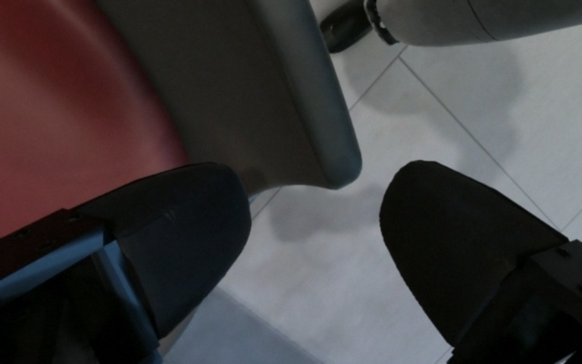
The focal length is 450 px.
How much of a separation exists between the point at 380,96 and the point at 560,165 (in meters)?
0.473

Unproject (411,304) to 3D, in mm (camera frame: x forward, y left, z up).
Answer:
(1060, -282, -288)

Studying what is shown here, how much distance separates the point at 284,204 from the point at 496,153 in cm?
48.7

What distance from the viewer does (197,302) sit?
0.250 ft

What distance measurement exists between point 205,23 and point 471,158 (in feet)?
3.161

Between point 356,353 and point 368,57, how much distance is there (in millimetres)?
676

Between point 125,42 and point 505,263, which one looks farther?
point 125,42

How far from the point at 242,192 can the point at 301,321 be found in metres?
0.984

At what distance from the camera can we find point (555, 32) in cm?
95.6

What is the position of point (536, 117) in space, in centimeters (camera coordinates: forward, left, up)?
(99.9, -54.4, 14.2)

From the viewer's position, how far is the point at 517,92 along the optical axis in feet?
3.199

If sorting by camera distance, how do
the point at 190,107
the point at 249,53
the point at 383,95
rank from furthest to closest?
the point at 383,95, the point at 190,107, the point at 249,53

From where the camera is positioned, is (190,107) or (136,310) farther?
(190,107)

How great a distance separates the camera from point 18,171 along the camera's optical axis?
0.847 feet

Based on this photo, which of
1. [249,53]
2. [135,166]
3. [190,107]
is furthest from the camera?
[135,166]

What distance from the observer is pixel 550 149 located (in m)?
1.025

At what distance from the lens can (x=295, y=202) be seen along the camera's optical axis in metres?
0.946

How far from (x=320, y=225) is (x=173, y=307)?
0.905 meters

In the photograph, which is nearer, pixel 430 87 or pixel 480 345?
pixel 480 345

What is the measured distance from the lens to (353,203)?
971 mm

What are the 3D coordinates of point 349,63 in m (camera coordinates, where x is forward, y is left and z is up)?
(0.895, -0.116, 0.235)

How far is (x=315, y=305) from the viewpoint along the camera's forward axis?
3.332 ft

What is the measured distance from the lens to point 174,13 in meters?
0.153
